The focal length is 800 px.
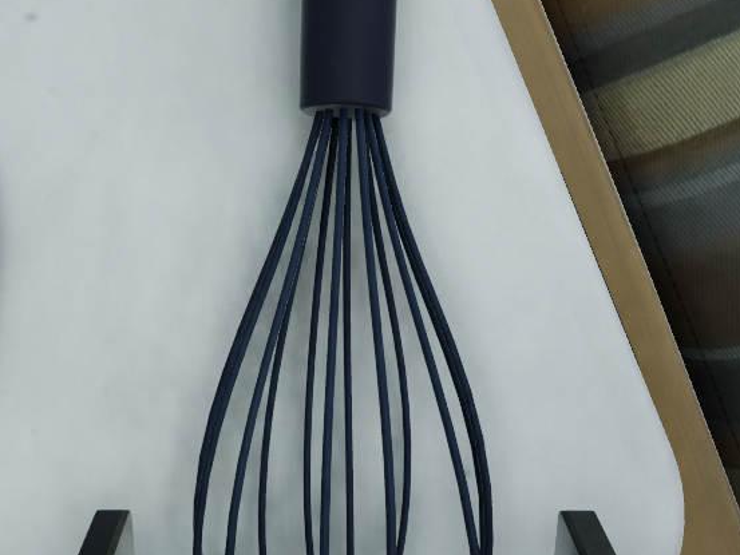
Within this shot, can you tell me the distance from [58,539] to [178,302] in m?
0.07

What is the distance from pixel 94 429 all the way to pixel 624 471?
5.24 inches

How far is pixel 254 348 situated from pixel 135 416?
3.4 centimetres

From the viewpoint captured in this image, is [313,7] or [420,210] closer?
[313,7]

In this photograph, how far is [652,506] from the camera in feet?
0.69

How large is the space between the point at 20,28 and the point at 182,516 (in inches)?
5.03

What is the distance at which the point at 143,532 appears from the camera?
0.661ft

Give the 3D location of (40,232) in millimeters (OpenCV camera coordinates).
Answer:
(-82, -11, 194)

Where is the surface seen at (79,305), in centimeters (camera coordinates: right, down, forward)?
(-7.2, 0.7, 19.6)

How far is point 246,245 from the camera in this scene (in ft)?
0.65

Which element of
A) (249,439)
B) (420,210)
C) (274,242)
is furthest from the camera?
(420,210)

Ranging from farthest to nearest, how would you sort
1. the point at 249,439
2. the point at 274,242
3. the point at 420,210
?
the point at 420,210 → the point at 274,242 → the point at 249,439

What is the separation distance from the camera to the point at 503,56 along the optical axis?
0.20 m

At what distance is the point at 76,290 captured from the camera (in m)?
0.20

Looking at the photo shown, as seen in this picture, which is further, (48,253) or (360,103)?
(48,253)

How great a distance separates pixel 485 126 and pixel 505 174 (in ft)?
0.04

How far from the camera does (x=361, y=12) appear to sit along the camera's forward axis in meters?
0.17

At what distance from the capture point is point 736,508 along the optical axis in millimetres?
252

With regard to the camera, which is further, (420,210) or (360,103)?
(420,210)

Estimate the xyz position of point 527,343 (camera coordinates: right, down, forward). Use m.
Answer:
(0.039, 0.016, 0.205)

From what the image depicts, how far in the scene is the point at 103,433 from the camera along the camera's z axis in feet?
0.65

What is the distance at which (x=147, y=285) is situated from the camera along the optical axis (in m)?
0.20

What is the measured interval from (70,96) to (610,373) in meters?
0.15
